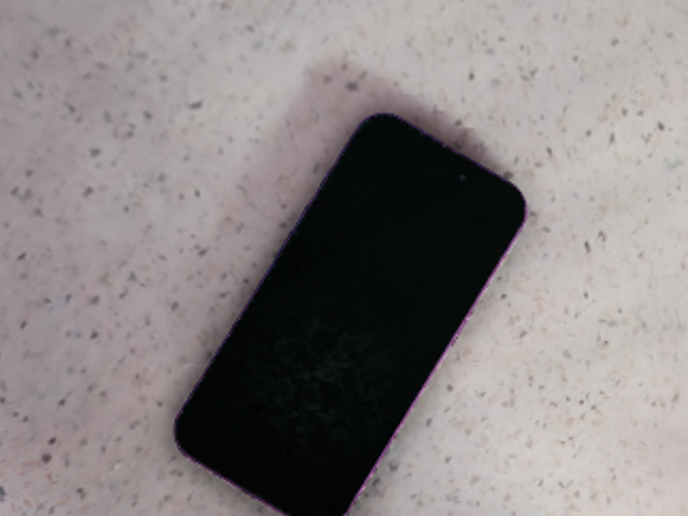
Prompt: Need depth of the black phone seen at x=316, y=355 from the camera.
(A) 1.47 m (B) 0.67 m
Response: (A) 1.47 m

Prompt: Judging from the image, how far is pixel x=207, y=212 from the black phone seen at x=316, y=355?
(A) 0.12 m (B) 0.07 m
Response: (B) 0.07 m

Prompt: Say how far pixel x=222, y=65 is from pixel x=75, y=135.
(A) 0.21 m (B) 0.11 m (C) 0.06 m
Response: (C) 0.06 m

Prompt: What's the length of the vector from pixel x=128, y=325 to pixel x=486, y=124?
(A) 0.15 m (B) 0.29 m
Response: (A) 0.15 m

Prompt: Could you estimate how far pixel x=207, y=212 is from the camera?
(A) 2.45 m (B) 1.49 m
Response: (B) 1.49 m

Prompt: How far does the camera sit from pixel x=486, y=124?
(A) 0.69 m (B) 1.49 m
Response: (B) 1.49 m

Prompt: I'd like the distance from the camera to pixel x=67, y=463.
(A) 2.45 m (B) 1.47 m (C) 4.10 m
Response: (B) 1.47 m

